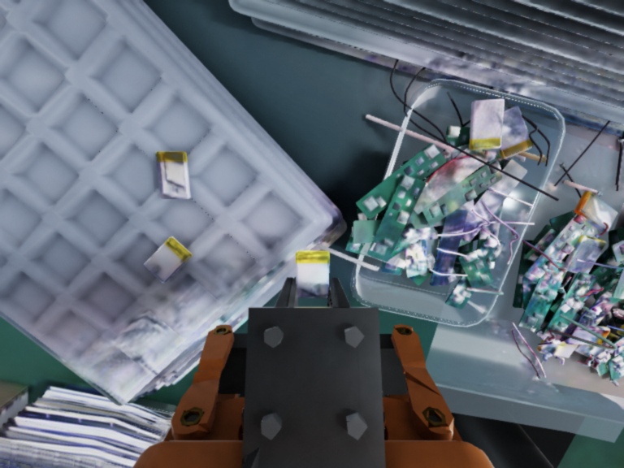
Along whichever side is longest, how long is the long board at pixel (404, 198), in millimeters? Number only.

66

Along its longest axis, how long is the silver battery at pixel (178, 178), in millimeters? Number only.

33

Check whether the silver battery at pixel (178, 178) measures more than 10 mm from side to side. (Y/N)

Y.

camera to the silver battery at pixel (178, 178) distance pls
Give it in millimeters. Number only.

196

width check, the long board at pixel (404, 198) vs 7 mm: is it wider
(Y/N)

Y.

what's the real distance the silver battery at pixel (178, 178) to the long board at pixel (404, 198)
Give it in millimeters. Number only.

162

